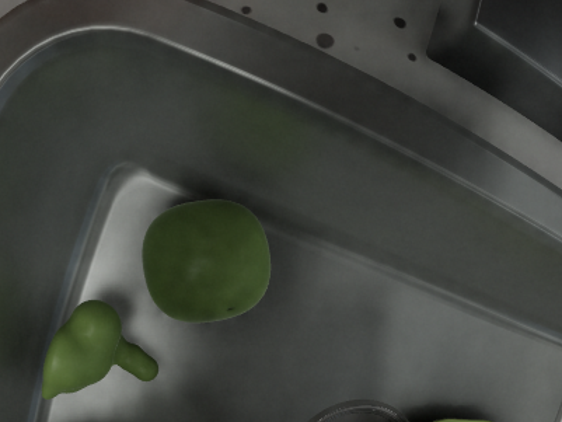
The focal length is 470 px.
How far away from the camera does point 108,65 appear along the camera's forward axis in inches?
3.20

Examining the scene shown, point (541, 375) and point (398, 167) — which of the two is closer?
point (398, 167)

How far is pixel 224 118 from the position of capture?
0.092 m

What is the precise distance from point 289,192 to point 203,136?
3.0 cm

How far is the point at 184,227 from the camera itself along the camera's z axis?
112 mm

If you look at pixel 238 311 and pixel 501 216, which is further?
pixel 238 311

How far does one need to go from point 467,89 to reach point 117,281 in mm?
111

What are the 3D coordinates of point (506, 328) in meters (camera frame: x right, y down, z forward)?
(0.088, 0.045, 0.164)

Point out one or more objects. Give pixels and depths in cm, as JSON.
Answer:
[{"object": "green vegetable", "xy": [88, 335], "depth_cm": 11.4}, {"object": "green round fruit", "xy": [191, 274], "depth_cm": 10.9}]

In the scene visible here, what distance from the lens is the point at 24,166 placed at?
0.085 m

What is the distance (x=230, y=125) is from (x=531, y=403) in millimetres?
167

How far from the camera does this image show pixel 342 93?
79mm

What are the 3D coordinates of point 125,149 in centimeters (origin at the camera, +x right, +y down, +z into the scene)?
(-4.6, -1.9, 13.2)

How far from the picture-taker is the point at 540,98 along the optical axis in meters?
0.083

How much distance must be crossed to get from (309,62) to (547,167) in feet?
0.197

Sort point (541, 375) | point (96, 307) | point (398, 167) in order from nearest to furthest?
point (398, 167) → point (96, 307) → point (541, 375)

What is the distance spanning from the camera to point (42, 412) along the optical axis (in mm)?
126

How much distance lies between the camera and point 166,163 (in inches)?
5.41
